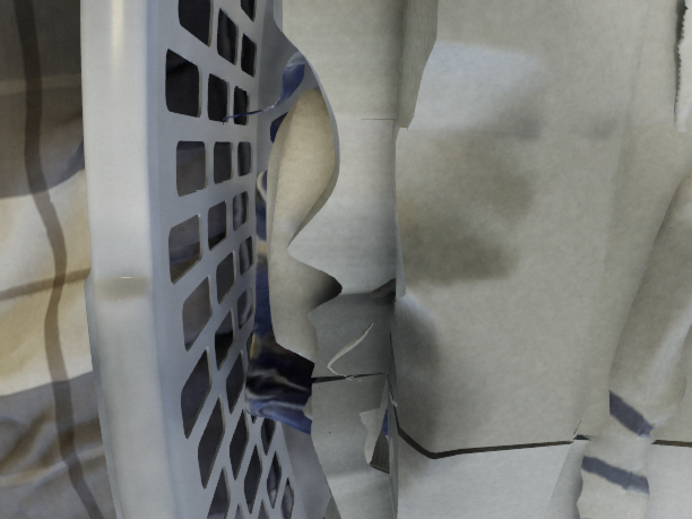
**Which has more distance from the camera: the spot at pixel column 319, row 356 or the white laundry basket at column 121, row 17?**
The spot at pixel column 319, row 356 sits farther back.

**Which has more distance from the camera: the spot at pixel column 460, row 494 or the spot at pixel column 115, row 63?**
The spot at pixel column 460, row 494 sits farther back.

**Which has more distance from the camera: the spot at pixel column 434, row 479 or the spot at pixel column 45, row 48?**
The spot at pixel column 45, row 48 sits farther back.

